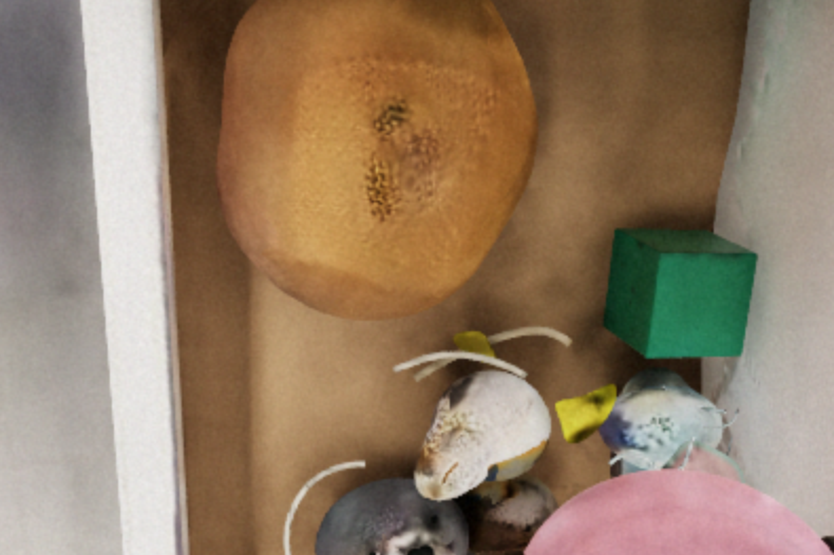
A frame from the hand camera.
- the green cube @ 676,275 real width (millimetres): 40
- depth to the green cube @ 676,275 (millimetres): 323
